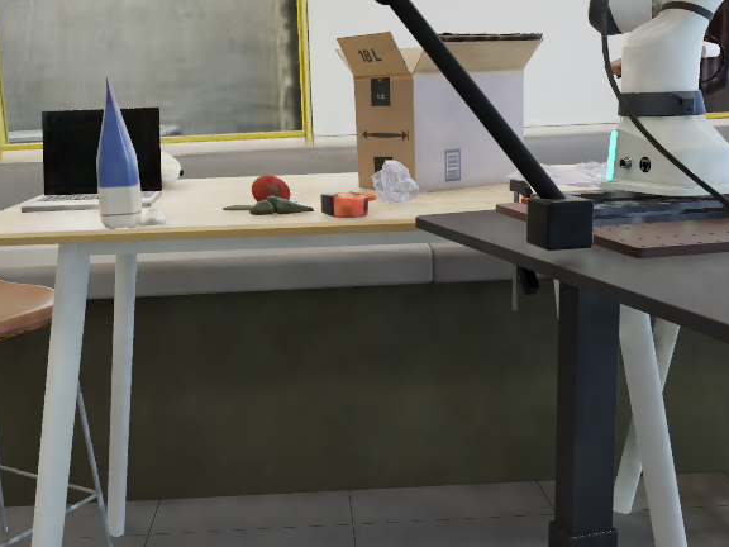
i need the depth for the surface at (530, 475)
9.8 feet
Between the surface at (403, 447) and the plush toy near (270, 203), what's the distance?
4.5 feet
Depth estimate for the plush toy near (270, 203), please.
5.9 feet
Estimate the true distance between the surface at (700, 266) and the surface at (271, 369).
6.3 feet
From where this photo was taken, how far away is the surface at (403, 447)?
9.6 feet
What is the distance between the camera and the surface at (318, 428)?
9.5 feet
Looking at this photo, what's the depth of the surface at (91, 322)?
9.1 feet
If I drew a straight line from the surface at (106, 114) to the surface at (530, 475), how long would it be?
6.3 feet
